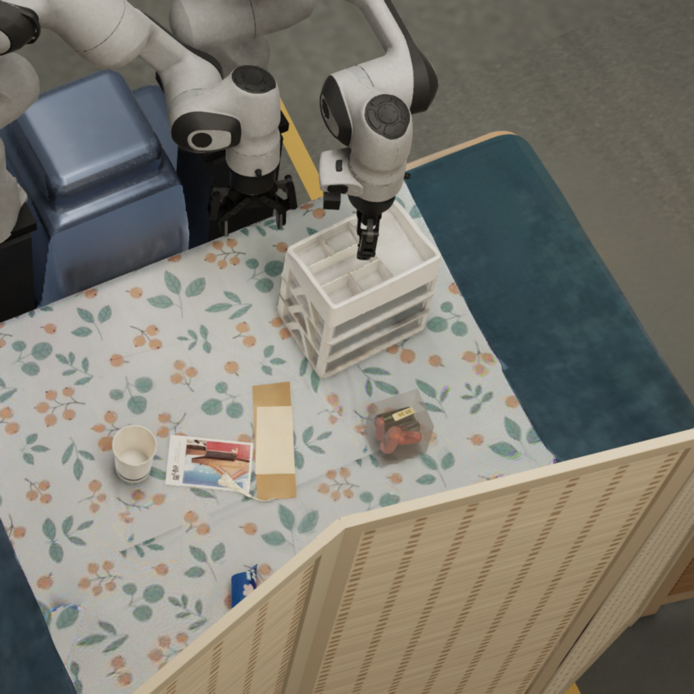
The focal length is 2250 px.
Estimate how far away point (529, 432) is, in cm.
387.2
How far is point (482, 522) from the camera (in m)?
2.86
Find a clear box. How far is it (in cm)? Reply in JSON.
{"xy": [390, 424], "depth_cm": 372.4}
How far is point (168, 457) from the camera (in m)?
3.78
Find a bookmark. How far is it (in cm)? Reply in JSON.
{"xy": [267, 402], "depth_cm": 384.7}
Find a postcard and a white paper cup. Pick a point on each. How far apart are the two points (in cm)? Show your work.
Postcard: pixel (207, 466), depth ~ 378.0 cm
White paper cup: pixel (137, 447), depth ~ 376.9 cm
Offset in the image plane ~ 11.9 cm
Depth offset = 378.0 - 376.9 = 1.1 cm
Total distance = sqrt(offset in the image plane**2 + depth offset**2) = sqrt(11.9**2 + 1.1**2) = 12.0 cm
